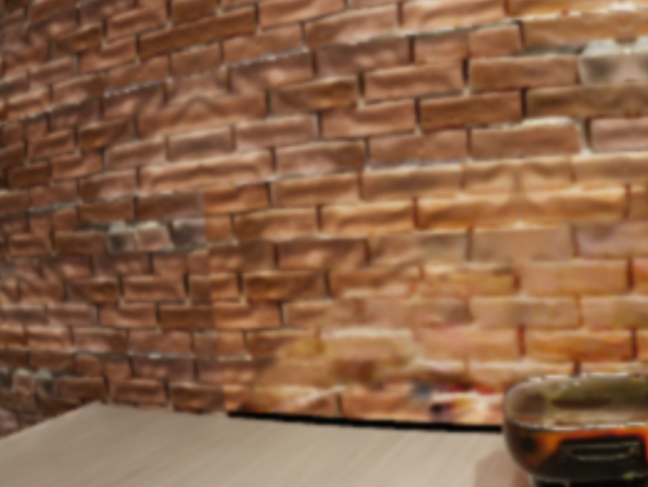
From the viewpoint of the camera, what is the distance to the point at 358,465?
1.330 metres

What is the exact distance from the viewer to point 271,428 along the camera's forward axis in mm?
1620

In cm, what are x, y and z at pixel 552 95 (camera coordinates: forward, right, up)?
(130.6, 44.0, 29.2)

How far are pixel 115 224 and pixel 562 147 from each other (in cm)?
116.7

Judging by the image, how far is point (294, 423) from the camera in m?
1.644

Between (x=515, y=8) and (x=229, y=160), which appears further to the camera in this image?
(x=229, y=160)

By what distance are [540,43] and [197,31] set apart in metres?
0.834

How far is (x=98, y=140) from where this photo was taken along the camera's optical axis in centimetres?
186.0

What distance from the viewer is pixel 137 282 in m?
1.833

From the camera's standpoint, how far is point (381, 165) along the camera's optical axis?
1.486m

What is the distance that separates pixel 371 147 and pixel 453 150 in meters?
0.182

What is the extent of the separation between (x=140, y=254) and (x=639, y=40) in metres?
1.304

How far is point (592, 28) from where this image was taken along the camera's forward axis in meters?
1.256

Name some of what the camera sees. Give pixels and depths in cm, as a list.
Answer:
- cooker pot (612,480): 98.4 cm

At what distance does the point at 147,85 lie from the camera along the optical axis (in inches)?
69.42

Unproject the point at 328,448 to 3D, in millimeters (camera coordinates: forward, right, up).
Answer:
(1448, 5, -431)
